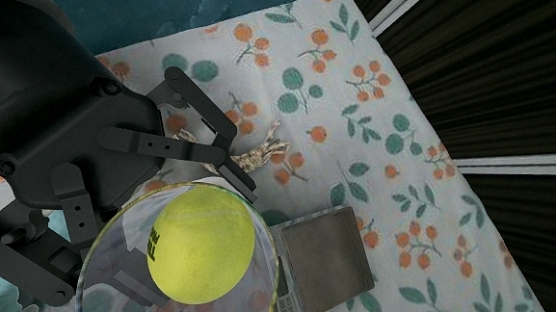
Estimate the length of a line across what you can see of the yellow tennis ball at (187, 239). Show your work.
Physical size ~ 5.9 cm
Opposite edges: (154, 223), (246, 269)
Size in the image = sqrt((246 - 154)**2 + (269 - 223)**2) = 103 px
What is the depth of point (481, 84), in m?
0.465
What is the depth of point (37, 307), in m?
0.172
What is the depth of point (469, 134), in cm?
54.0
